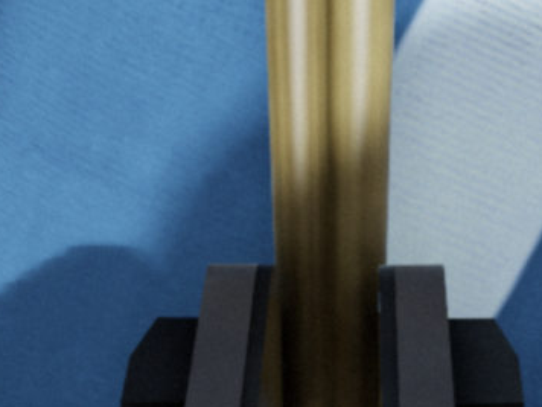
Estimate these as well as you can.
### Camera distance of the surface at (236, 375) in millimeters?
113

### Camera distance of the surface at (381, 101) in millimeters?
124

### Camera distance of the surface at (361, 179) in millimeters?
126

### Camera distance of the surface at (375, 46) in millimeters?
122

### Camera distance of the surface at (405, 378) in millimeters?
111

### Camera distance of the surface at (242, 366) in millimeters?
114

